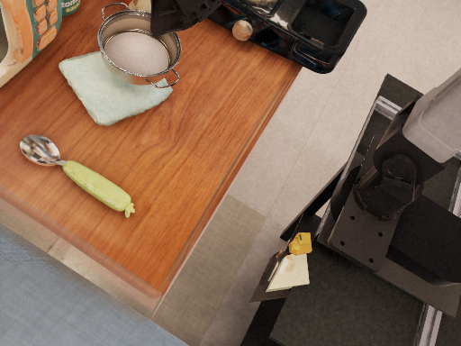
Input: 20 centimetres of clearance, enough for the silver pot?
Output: Yes.
